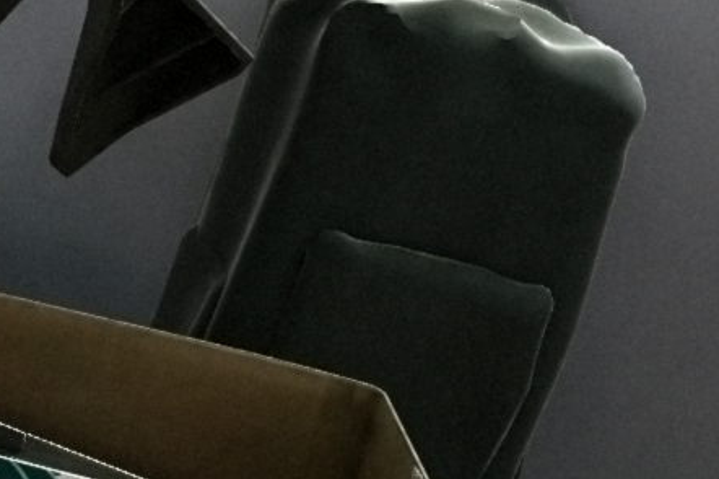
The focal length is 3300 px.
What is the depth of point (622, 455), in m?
2.895
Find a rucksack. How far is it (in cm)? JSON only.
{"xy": [436, 224], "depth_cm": 262.5}
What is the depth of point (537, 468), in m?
2.918
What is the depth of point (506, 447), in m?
2.683
